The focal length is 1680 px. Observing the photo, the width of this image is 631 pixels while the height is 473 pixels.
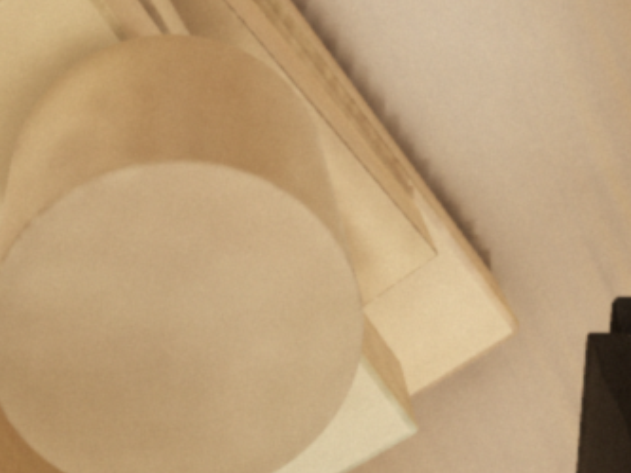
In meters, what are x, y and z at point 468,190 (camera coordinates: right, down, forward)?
(0.020, -0.006, 0.223)

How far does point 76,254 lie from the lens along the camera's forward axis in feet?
0.410

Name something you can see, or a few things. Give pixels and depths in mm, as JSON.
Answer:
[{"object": "wooden cylinder", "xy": [230, 362], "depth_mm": 130}]

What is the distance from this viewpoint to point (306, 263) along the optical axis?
12.7 cm

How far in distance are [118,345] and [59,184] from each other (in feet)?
0.044

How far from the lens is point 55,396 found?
13.0cm

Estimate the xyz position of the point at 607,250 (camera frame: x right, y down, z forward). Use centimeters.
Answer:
(3.9, 0.2, 22.9)

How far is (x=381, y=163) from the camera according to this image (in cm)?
20.3

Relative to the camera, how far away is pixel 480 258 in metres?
0.226

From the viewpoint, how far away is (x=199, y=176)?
4.85 inches

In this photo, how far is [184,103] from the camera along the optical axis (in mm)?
133

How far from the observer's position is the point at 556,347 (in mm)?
234

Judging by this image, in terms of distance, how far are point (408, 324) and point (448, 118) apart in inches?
1.07

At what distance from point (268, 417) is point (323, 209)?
17 mm
